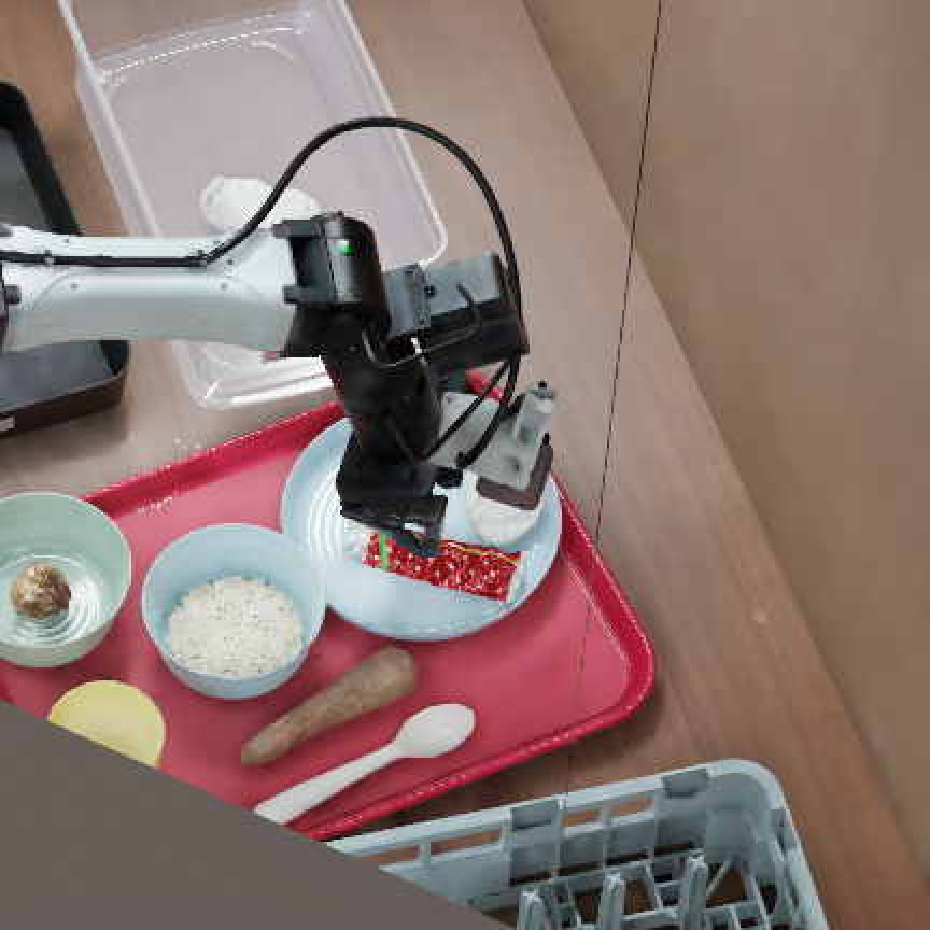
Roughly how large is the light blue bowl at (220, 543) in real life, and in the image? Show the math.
Physical size ≈ 11.6 cm
Opposite edges: (157, 647), (316, 568)
Apparent size = √((316 − 157)² + (647 − 568)²) = 178 px
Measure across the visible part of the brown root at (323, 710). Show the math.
Physical size ≈ 12.9 cm
Opposite edges: (241, 755), (415, 661)
Apparent size = √((415 − 241)² + (755 − 661)²) = 198 px
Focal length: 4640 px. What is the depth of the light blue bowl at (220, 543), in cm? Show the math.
Distance from the camera = focal length × physical size / apparent size = 4640 × 11.6 / 178 = 302.4 cm
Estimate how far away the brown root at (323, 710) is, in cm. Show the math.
Distance from the camera = focal length × physical size / apparent size = 4640 × 12.9 / 198 = 302.3 cm
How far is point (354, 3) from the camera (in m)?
3.340
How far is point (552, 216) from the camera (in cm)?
322.9
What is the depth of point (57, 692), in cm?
301.6
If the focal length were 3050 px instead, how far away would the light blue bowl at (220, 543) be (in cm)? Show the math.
Distance from the camera = focal length × physical size / apparent size = 3050 × 11.6 / 178 = 198.8 cm
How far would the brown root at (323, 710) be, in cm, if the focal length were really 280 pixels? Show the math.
Distance from the camera = focal length × physical size / apparent size = 280 × 12.9 / 198 = 18.2 cm
